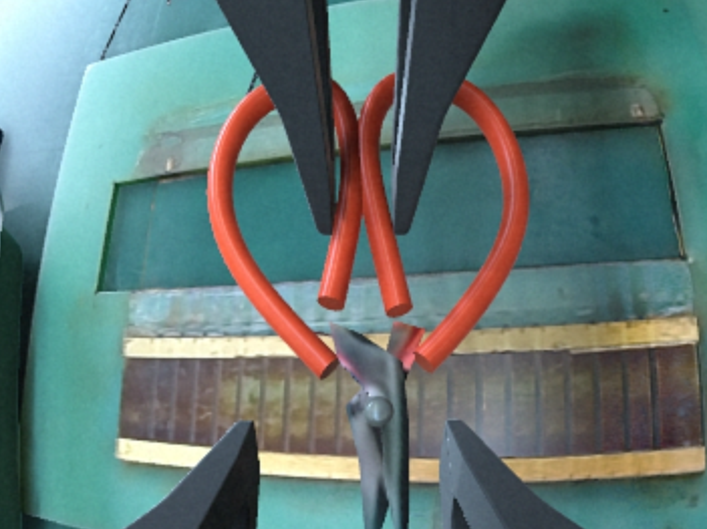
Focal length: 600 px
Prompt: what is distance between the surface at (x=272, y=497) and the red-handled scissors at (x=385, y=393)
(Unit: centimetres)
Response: I'd say 15.4 centimetres.

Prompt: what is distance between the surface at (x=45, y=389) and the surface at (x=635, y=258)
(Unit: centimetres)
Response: I'd say 31.4 centimetres.

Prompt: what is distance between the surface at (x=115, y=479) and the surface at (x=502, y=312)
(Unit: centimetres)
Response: I'd say 20.7 centimetres.

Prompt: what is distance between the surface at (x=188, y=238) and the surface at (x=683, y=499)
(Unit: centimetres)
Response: I'd say 27.0 centimetres.

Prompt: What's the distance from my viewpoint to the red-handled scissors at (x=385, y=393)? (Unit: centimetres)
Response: Roughly 12.3 centimetres from the viewpoint.

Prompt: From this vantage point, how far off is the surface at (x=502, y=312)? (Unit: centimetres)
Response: Roughly 24.6 centimetres from the viewpoint.

